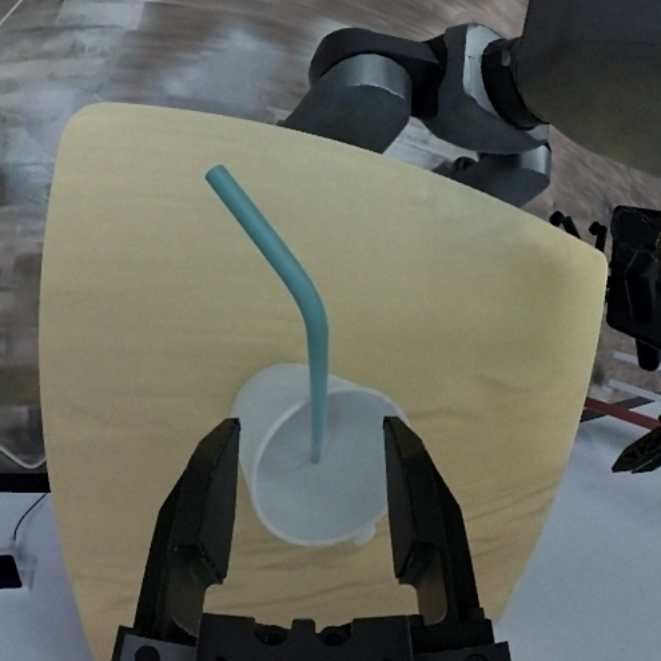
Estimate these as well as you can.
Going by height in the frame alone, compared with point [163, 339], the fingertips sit lower.
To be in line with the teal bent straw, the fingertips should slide 0.025 m left.
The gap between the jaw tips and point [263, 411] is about 0.080 m.
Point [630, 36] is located 0.241 m from the end effector's fingertips.
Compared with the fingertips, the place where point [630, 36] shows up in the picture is higher.
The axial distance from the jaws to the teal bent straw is 0.031 m.
